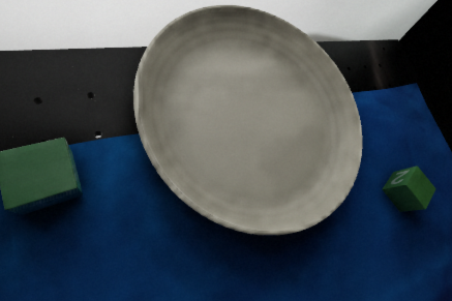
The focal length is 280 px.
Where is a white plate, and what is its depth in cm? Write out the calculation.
Pixel: (201, 91)
Edges: (159, 31), (336, 208)
Size in the image = sqrt((336 - 159)^2 + (208 - 31)^2) = 250 px
True size: about 19.8 cm
Depth = focal length * true size / size in the image = 280 * 19.8 / 250 = 22.2 cm
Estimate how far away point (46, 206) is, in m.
0.160
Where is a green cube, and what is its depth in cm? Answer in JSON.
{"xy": [25, 192], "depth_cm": 13.9}
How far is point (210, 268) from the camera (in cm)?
18.9
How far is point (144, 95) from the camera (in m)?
0.198
